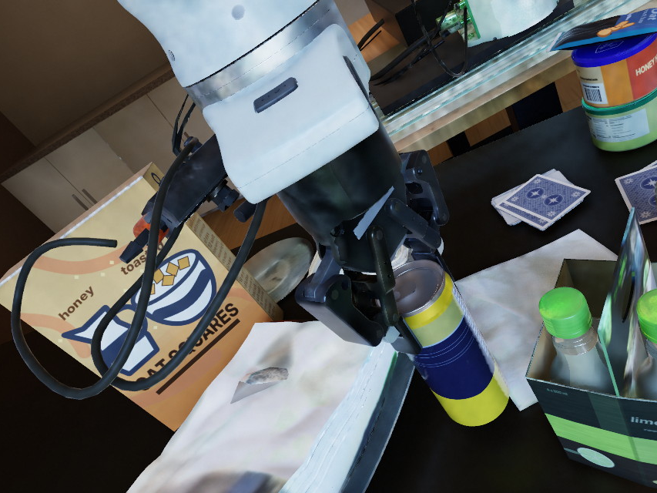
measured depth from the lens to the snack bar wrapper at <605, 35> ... 523 millimeters
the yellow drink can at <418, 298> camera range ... 329 millimeters
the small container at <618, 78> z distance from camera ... 523 millimeters
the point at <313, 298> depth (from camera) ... 268 millimeters
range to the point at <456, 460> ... 405 millimeters
